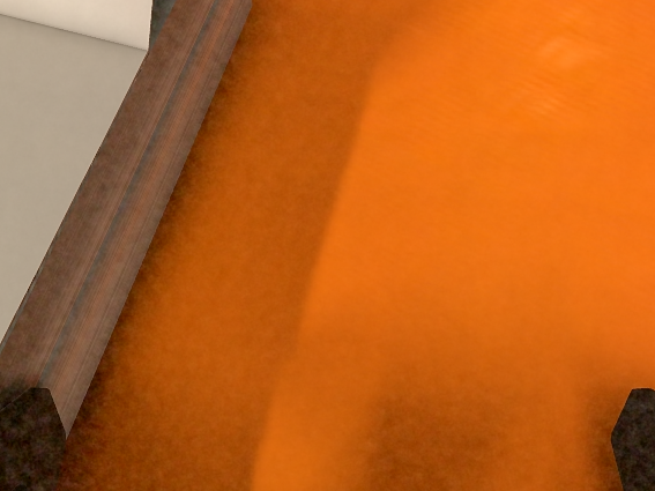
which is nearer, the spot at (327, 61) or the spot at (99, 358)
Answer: The spot at (99, 358) is closest.
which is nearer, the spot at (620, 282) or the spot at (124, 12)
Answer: The spot at (124, 12) is closest.
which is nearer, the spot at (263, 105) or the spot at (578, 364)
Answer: The spot at (578, 364) is closest.
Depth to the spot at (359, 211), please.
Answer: It's about 14.5 centimetres away.
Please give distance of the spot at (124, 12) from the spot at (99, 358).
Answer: I get 6.9 centimetres.
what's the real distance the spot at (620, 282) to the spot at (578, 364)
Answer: Estimated: 2.3 centimetres.
